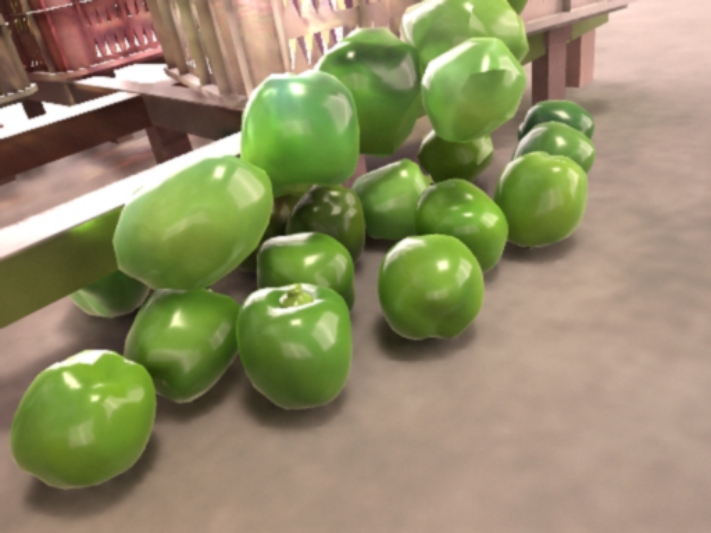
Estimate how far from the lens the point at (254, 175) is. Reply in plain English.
Roughly 34.6 centimeters from the viewpoint.
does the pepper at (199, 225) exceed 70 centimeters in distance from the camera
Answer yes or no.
No.
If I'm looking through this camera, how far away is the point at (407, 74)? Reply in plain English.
44.9 centimeters from the camera.
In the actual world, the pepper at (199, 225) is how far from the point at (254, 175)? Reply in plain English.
Looks like 4.6 centimeters.
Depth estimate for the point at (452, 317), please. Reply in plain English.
I'd estimate 36.6 centimeters.
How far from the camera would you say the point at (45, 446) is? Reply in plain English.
That's 29.0 centimeters.
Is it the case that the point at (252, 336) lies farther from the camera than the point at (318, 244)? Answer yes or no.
No.
